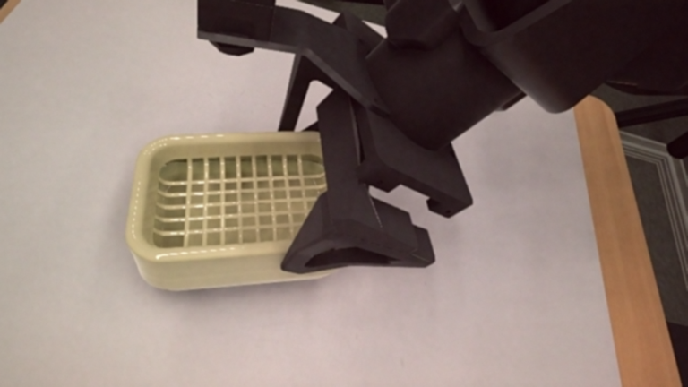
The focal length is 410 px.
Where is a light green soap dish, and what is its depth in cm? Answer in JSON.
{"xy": [181, 262], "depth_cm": 20.6}
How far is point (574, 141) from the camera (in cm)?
39.3
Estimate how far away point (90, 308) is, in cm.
23.5
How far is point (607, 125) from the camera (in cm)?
44.5
